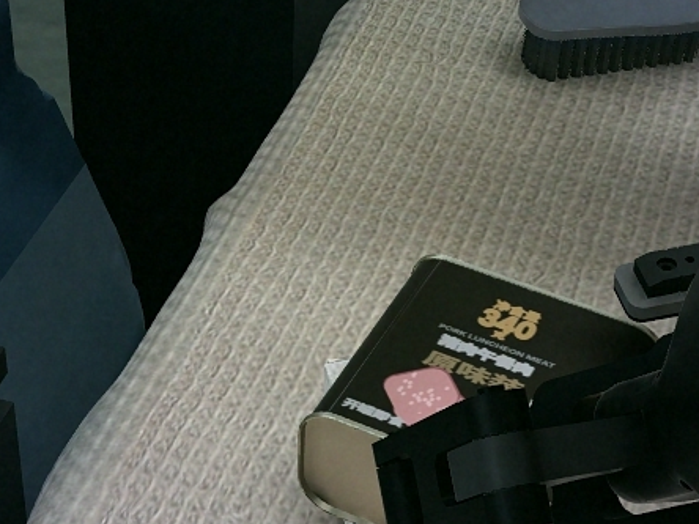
From the camera's viewpoint, the farther of the grey brush seen at 679,14 and the spot at pixel 232,99 is the spot at pixel 232,99.
As far as I can tell, the spot at pixel 320,35 is 1.101 m from the camera.
The spot at pixel 621,480 appears at a camera distance of 0.327 m.
From the camera's viewpoint, the closer of the spot at pixel 216,394 and the spot at pixel 292,115 is the spot at pixel 216,394.
As far as I can tell, the spot at pixel 491,487 is 0.317 m from the camera.
The camera sees the spot at pixel 320,444 at a depth of 0.606 m.
Taking depth into account, the grey brush seen at 679,14 and the spot at pixel 320,35 are 0.244 m apart.
